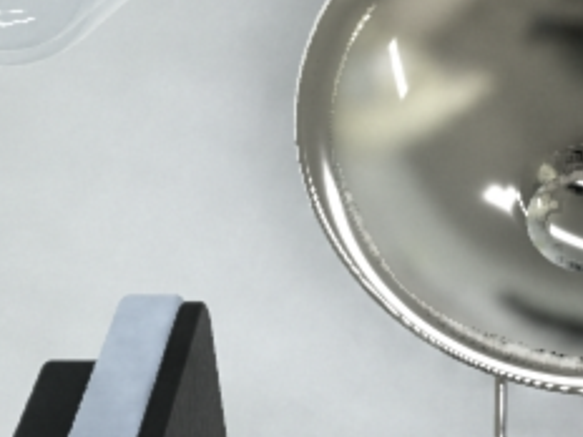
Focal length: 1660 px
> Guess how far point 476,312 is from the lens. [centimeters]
27.0 cm
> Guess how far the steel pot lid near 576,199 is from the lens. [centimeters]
23.7 cm
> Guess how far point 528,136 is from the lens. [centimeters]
24.6 cm
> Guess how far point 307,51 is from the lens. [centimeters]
25.8 cm
